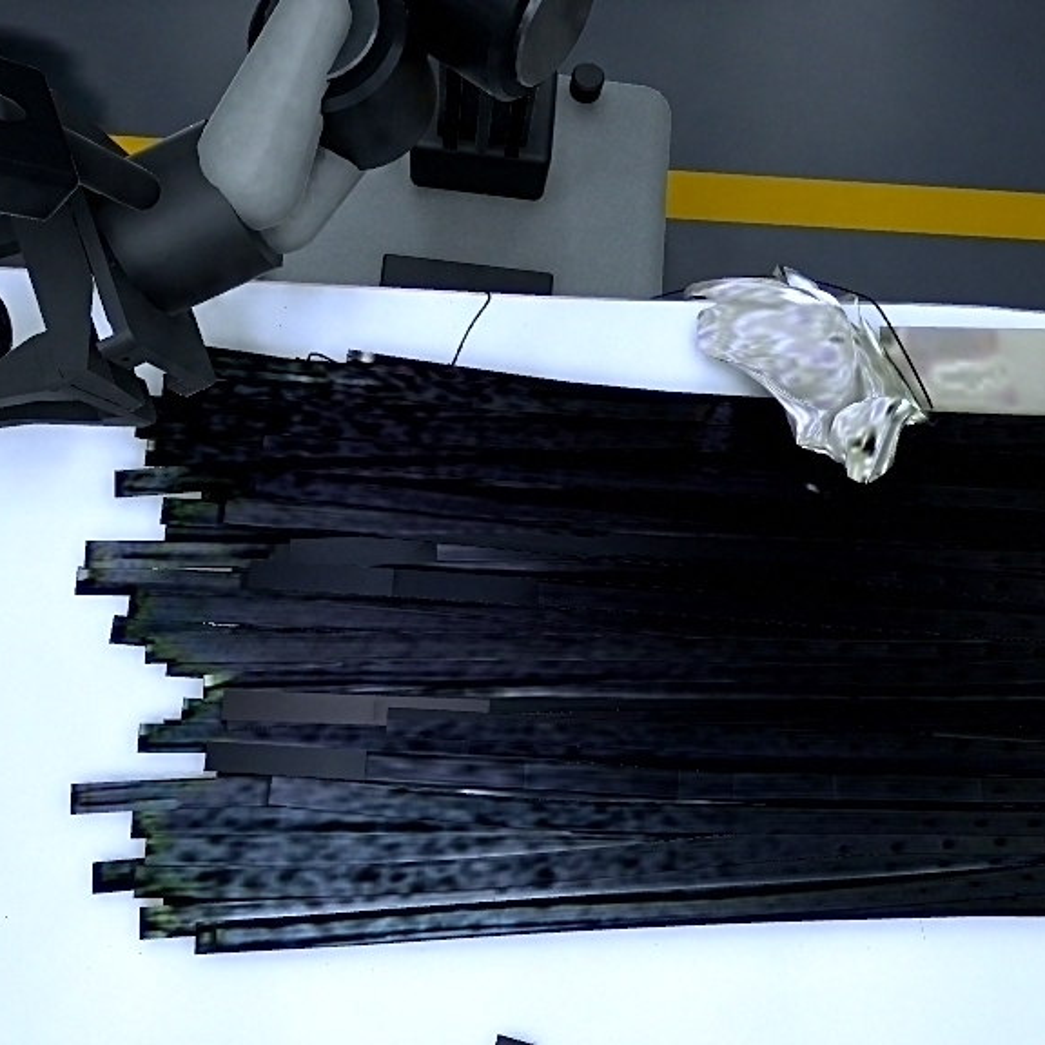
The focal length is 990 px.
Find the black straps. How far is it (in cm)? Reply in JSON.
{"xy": [906, 625], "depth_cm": 49.6}
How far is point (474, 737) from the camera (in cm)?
46.3
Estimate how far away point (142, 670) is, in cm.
46.6
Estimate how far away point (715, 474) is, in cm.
50.1
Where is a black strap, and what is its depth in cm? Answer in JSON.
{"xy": [292, 710], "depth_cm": 45.9}
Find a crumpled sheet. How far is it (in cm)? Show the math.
Pixel: (864, 419)
Opposite edges: (731, 277), (897, 437)
Apparent span = √((897 - 731)² + (437 - 277)²) = 231 px
True span ≈ 12.1 cm
Distance from the camera = focal length × true span / apparent span = 990 × 12.1 / 231 = 51.9 cm
